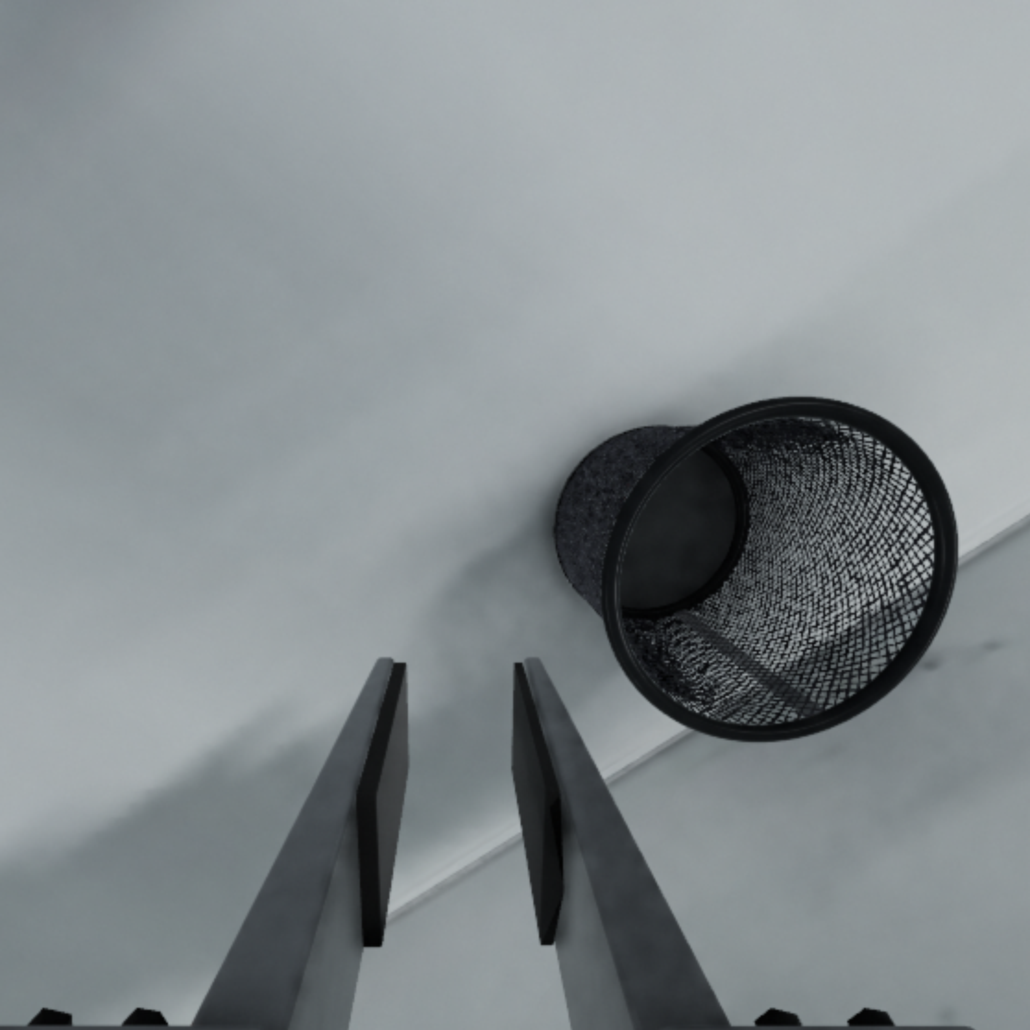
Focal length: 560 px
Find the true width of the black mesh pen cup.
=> 9.6 centimetres
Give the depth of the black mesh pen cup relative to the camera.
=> 24.1 centimetres
